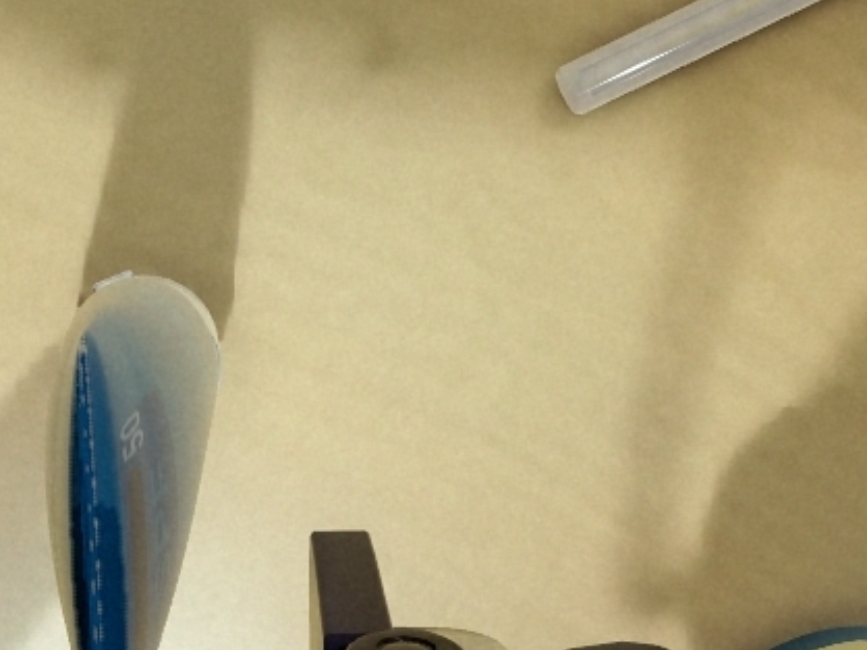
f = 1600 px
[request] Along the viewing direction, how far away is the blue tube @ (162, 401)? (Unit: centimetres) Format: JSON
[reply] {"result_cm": 20.4}
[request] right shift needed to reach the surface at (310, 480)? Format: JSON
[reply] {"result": true}
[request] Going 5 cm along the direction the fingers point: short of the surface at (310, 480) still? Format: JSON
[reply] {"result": true}
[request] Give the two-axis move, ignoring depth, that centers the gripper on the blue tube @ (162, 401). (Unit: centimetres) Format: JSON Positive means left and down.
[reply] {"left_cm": -0.3, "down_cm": -2.4}
